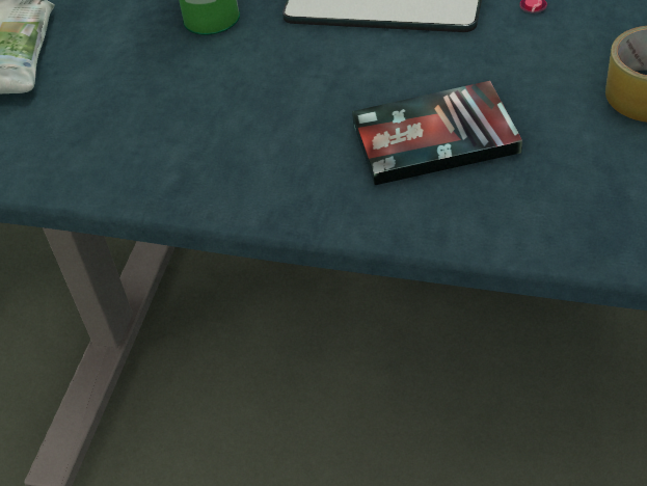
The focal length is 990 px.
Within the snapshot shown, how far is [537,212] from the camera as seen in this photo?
923 mm

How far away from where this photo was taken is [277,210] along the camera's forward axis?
956 millimetres

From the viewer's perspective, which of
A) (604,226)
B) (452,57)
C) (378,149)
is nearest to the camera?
(604,226)

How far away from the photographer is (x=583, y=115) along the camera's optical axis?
1005 mm

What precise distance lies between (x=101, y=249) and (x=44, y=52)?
53.1cm

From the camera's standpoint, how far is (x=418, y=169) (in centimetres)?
96.3

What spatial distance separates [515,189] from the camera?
945mm

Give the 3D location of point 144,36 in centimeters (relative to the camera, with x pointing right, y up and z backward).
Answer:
(-21.3, 24.5, -117.1)

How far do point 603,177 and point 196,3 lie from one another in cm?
49.7

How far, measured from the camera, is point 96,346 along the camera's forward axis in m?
1.764

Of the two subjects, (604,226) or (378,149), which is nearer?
(604,226)

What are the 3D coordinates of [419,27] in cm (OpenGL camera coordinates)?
(10.8, 24.4, -112.4)

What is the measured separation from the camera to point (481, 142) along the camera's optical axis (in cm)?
96.8

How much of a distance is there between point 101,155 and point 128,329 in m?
0.797

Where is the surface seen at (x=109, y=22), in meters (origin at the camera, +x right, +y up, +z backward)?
(-0.261, 0.269, -1.198)

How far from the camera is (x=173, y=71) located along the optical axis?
1.120m

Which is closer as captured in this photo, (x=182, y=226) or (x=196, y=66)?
(x=182, y=226)

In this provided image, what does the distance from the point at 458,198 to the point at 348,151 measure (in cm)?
12.9

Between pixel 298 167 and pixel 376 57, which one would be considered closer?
pixel 298 167

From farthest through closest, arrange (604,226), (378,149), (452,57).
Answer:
(452,57), (378,149), (604,226)

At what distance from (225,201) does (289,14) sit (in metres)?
0.301

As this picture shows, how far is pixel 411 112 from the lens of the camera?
1008mm

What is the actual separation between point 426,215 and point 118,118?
1.195ft
